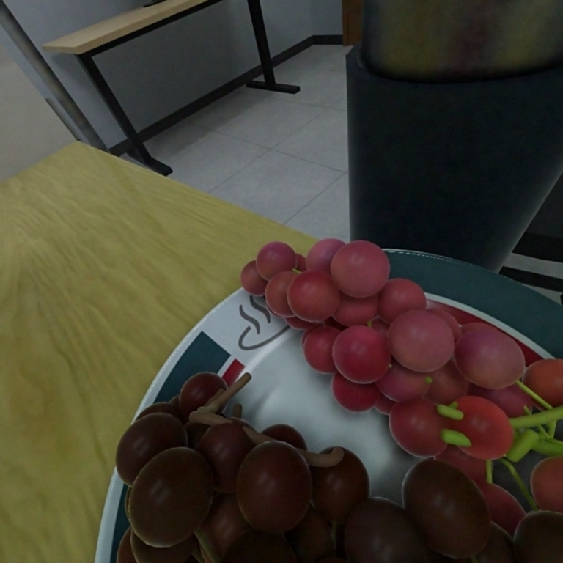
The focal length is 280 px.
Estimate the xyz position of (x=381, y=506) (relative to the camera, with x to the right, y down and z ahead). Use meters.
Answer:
(0.023, 0.053, 0.065)

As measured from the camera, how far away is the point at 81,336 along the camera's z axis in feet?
0.618

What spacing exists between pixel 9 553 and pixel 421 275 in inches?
8.88

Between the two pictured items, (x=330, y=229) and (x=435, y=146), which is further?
(x=330, y=229)

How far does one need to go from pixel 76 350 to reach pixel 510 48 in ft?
0.939

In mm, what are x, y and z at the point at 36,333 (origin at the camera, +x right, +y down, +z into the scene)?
(-175, 37, 199)

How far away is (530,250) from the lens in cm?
49.3

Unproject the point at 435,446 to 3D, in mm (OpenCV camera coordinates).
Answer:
(48, 51, 86)

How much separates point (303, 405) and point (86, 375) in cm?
13.5

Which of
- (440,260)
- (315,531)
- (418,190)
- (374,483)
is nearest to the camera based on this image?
(315,531)

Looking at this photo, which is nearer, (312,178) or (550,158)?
(550,158)

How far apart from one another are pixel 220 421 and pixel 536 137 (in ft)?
0.660

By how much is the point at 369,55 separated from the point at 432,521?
218 millimetres

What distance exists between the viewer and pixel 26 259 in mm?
261

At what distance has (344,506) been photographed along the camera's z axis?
0.071 metres

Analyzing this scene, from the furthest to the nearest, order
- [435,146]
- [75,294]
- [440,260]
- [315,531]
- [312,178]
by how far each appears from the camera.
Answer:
[312,178] → [75,294] → [435,146] → [440,260] → [315,531]

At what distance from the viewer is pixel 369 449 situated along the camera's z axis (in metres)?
0.112

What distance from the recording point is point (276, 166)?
1683 millimetres

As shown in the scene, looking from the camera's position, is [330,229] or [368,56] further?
[330,229]

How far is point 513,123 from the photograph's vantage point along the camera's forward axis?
5.51 inches

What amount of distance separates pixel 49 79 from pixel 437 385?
597 mm

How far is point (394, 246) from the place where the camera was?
0.233 meters

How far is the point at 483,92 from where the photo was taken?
13.2cm
